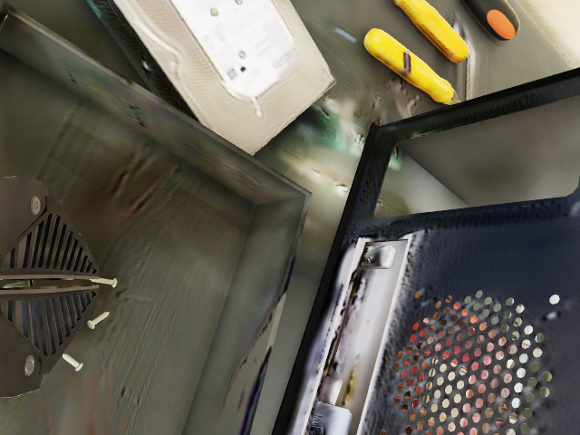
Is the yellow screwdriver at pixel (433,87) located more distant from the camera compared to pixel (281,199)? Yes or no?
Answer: yes
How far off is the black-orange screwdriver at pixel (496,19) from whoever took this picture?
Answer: Somewhere near 18.1 inches.
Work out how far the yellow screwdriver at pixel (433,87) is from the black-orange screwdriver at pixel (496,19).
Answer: Somewhere around 4.4 inches.
